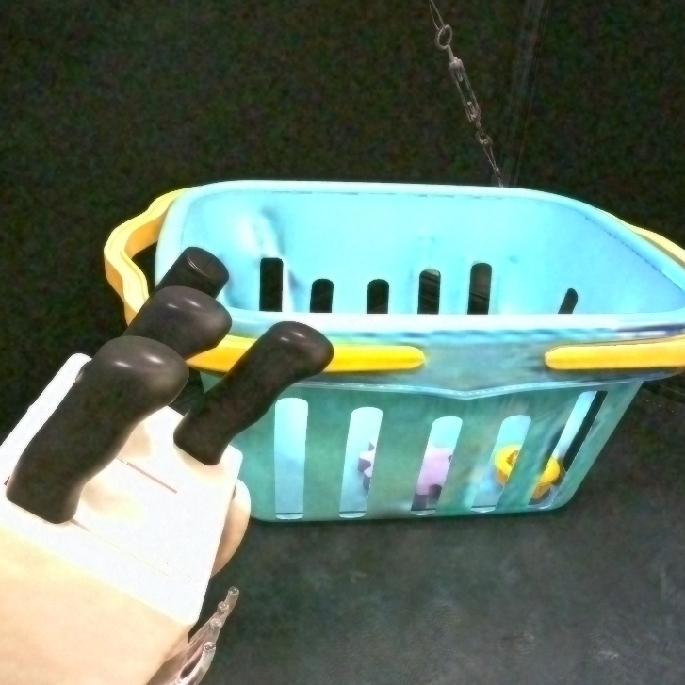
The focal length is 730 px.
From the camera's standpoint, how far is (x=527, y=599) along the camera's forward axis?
1.063 ft

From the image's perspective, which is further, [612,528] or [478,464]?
[612,528]

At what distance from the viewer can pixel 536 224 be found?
438mm

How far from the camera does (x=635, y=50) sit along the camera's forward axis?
61.1 centimetres

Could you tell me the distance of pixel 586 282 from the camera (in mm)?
406

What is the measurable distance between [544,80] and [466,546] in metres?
0.48

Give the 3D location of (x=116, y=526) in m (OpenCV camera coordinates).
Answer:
(-0.057, 0.046, 0.181)

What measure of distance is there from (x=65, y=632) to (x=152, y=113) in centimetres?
28.1

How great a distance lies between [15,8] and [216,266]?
0.647ft

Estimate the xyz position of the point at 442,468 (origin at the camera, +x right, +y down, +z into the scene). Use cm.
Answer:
(5.3, 6.7, 38.3)

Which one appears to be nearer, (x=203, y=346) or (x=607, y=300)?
(x=203, y=346)

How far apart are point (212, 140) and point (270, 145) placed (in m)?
0.05

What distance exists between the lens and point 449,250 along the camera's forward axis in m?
0.44

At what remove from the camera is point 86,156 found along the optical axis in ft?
1.18

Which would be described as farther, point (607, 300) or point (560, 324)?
point (607, 300)

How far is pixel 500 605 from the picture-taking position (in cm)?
32.0

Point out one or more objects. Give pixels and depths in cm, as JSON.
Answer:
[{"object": "toy knife", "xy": [271, 365], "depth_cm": 20.2}]

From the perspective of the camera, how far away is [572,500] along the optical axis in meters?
0.39
